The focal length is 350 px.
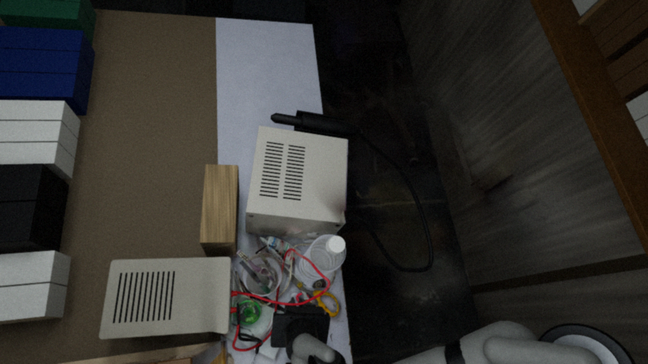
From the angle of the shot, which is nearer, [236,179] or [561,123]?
[236,179]

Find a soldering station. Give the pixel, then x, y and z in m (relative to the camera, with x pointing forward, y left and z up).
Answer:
(310, 179), at (0.683, 0.027, 0.004)

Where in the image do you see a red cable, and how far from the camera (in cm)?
(311, 263), 63.2 cm

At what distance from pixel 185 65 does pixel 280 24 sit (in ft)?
1.008

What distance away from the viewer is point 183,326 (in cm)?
55.3

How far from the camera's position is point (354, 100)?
1887mm

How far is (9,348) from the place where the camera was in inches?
23.97

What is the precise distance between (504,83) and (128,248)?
1386 mm

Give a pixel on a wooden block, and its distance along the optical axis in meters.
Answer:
[212, 227], 0.611 meters

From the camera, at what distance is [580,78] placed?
1082 millimetres

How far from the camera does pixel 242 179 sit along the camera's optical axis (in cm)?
81.6

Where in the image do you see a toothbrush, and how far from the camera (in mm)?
(258, 269), 667 mm

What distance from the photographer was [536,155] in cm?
122.9

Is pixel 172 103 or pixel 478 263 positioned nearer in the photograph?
pixel 172 103

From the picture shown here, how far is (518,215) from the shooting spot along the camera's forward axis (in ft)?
4.331

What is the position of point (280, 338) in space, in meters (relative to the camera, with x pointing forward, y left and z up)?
(0.620, 0.078, -0.279)

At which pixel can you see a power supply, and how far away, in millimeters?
(176, 285), 574 millimeters

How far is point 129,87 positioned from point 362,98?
127.8 centimetres

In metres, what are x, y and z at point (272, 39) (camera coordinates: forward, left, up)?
(0.993, 0.147, 0.407)

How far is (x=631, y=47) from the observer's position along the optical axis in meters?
1.103

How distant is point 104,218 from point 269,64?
0.555 meters

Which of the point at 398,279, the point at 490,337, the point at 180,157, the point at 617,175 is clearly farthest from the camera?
the point at 398,279
